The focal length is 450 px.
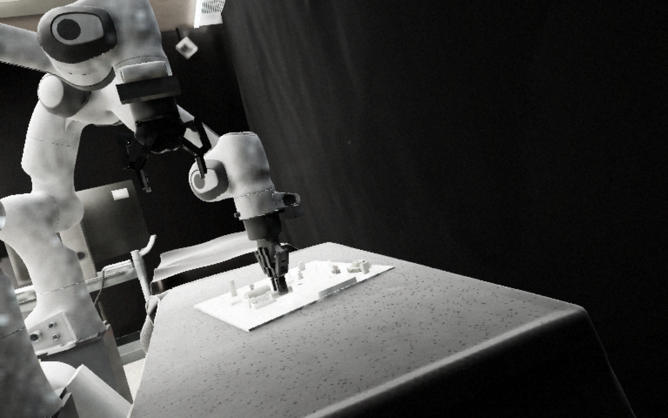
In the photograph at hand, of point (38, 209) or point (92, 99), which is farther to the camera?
point (38, 209)

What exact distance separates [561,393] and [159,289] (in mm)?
1578

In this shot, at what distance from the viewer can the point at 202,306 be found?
1.15 metres

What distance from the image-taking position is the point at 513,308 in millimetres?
661

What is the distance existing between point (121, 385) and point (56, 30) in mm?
898

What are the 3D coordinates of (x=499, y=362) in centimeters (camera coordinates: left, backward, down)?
(-20.3, -54.7, 18.8)

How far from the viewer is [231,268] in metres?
1.88

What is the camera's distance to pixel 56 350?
1.07 metres

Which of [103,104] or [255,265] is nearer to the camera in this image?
[103,104]

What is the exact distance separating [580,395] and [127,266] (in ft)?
6.25

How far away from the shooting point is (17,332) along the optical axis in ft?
2.22

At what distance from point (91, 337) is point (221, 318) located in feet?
1.22

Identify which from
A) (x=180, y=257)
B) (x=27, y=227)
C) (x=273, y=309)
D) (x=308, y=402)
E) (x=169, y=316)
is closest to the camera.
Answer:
(x=308, y=402)

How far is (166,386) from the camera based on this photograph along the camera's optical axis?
2.282 ft

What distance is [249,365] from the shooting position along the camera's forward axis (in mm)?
696

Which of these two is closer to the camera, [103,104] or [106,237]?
[103,104]

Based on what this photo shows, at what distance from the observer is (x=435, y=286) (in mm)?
855

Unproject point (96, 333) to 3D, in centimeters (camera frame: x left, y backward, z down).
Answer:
(59.8, -112.5, 31.5)

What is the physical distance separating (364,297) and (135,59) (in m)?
0.59

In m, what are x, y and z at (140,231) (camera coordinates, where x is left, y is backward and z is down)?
(0.926, -2.133, 0.106)

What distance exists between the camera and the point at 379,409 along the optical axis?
0.50m

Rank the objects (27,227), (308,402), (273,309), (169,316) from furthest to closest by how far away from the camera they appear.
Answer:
(169,316)
(27,227)
(273,309)
(308,402)

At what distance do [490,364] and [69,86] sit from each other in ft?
3.21
